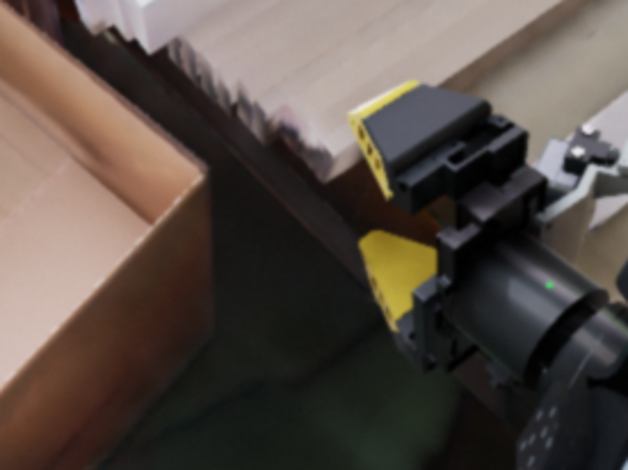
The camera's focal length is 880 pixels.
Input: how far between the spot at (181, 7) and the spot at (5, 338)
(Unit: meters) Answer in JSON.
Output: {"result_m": 0.452}
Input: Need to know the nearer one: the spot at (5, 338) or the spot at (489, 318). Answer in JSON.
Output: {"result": "spot at (489, 318)"}
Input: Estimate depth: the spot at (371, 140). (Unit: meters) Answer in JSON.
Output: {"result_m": 0.403}
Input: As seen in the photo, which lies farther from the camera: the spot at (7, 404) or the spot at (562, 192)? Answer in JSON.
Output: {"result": "spot at (7, 404)"}
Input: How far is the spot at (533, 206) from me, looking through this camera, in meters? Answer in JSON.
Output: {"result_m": 0.407}
